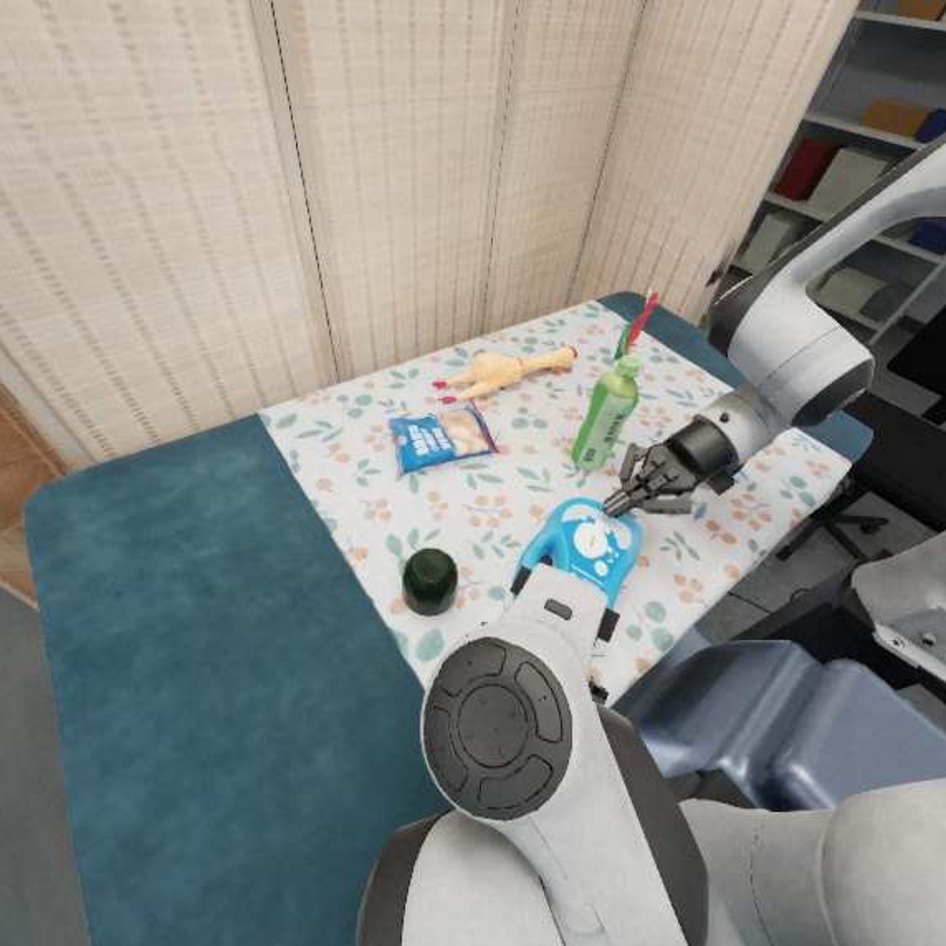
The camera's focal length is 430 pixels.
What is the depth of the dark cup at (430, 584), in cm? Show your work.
True size ≈ 9.2 cm
Edge pixels: (430, 547), (430, 616)
Size in pixels = 616 − 547 = 69 px
Depth = focal length × true size ÷ size in pixels = 430 × 9.2 ÷ 69 = 57.3 cm
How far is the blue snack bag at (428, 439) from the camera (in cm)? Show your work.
True size ≈ 17.3 cm
Edge pixels: (395, 448), (485, 425)
Size in pixels = √((485 − 395)² + (448 − 425)²) = 93 px
Depth = focal length × true size ÷ size in pixels = 430 × 17.3 ÷ 93 = 80.0 cm
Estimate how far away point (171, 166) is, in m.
0.579
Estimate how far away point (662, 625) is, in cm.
59.4
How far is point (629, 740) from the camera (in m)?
0.221
